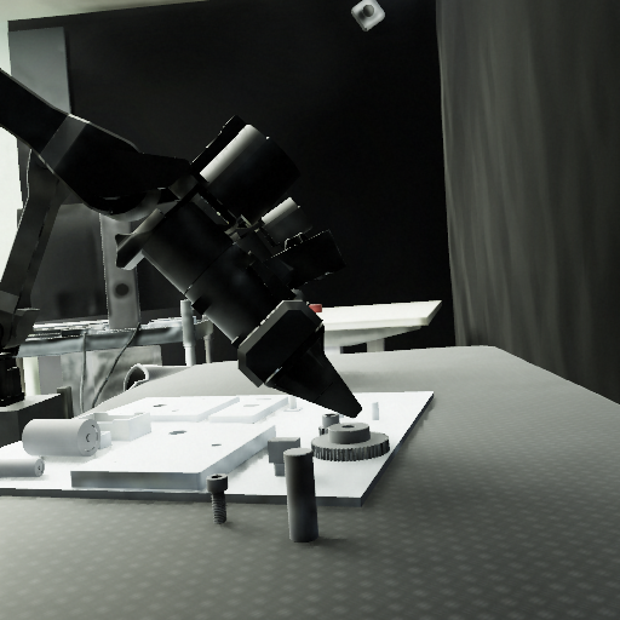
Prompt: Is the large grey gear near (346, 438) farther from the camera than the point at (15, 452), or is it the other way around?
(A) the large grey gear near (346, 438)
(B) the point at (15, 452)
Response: (B)

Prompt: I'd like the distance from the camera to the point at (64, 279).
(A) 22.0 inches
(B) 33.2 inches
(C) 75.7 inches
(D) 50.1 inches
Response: (C)

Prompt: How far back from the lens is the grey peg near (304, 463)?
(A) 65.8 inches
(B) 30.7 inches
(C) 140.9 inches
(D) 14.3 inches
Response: (D)

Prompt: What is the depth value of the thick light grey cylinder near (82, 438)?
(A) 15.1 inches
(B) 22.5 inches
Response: (B)

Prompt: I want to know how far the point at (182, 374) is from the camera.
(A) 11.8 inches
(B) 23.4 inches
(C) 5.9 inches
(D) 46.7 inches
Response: (D)

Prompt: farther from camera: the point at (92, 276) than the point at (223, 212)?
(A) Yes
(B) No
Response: (A)

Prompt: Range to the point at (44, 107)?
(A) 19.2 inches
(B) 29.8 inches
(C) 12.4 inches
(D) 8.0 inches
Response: (A)

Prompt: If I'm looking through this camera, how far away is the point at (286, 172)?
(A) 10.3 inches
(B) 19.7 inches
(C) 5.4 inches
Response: (B)

